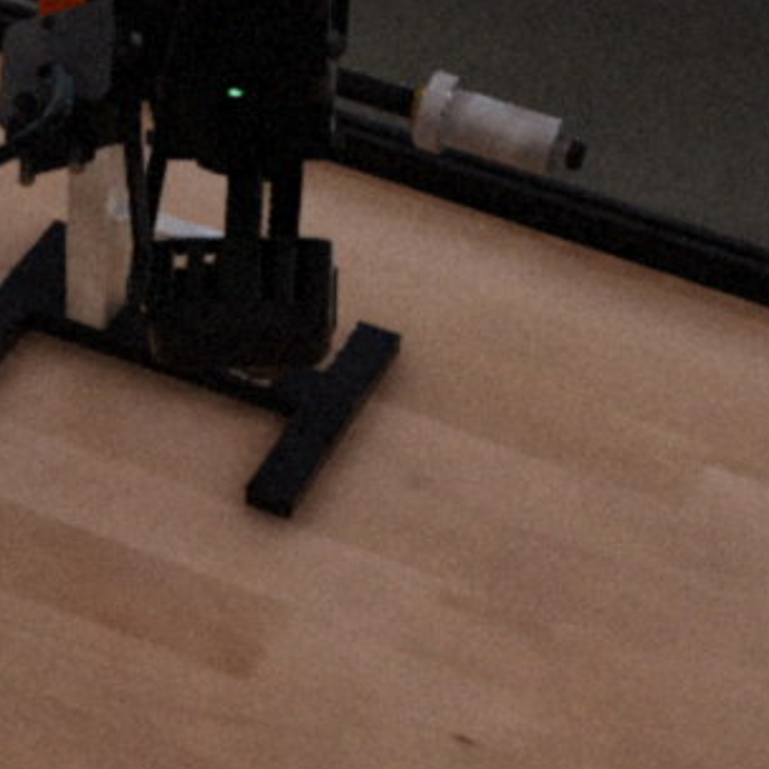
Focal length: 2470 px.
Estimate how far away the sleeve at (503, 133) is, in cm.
94.9
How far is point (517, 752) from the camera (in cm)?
100.0
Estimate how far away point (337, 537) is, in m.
1.077
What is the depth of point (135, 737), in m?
0.992
